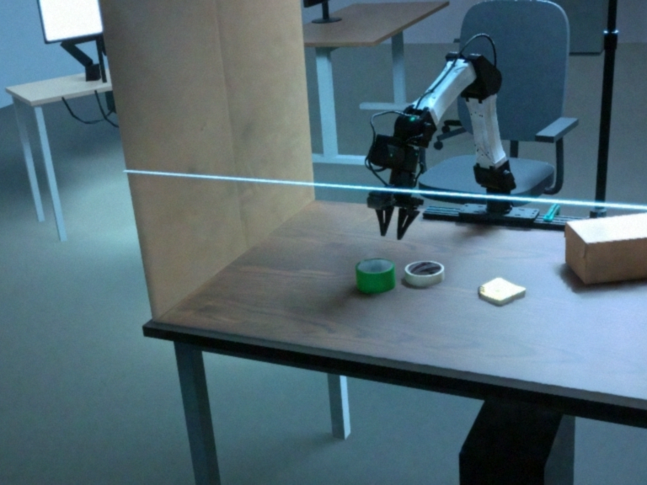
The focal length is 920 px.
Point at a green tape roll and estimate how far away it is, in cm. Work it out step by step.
Pixel: (380, 274)
Endpoints: (356, 277), (394, 274)
Size in the image = sqrt((394 - 356)^2 + (277 - 274)^2) = 38 px
Physical size: about 8.7 cm
Distance = focal length * physical size / size in the image = 920 * 8.7 / 38 = 210.6 cm
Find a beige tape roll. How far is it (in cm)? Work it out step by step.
Pixel: (416, 279)
Endpoints: (405, 273), (443, 273)
Size in the image = 443 - 405 = 38 px
Physical size: about 8.7 cm
Distance = focal length * physical size / size in the image = 920 * 8.7 / 38 = 210.6 cm
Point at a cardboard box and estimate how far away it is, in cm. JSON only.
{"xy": [614, 249], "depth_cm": 199.7}
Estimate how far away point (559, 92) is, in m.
3.64
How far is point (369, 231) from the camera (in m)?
2.44
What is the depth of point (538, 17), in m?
3.63
